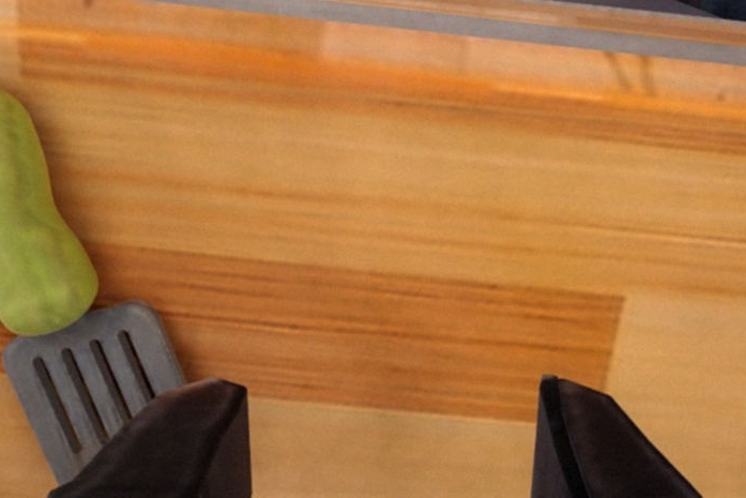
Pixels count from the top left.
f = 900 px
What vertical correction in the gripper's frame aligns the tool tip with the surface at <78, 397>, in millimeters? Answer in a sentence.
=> The gripper's vertical error to the surface at <78, 397>, expressed in its own frame, is 18 mm down.
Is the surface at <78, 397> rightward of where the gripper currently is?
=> No.
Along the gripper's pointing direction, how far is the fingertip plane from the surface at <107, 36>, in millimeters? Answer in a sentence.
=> In the gripper's forward direction, the gap from the tips to the surface at <107, 36> measures 46 mm.
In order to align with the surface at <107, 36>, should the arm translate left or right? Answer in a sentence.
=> Horizontally, the surface at <107, 36> is offset from the gripper to the left.
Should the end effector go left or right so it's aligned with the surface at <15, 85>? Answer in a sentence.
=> The side of the gripper that the surface at <15, 85> is on is the left.
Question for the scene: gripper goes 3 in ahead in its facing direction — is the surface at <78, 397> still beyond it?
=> No.
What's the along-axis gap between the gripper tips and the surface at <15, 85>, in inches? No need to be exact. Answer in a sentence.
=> To be level with the surface at <15, 85>, the gripper must still advance 2 in.
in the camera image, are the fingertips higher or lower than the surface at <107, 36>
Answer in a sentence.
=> The fingertips are lower in the camera image.
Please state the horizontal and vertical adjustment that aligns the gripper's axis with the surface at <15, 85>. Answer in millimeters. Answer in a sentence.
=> The in-plane displacement from the gripper axis to the surface at <15, 85> amounts to 68 mm left and 44 mm up.
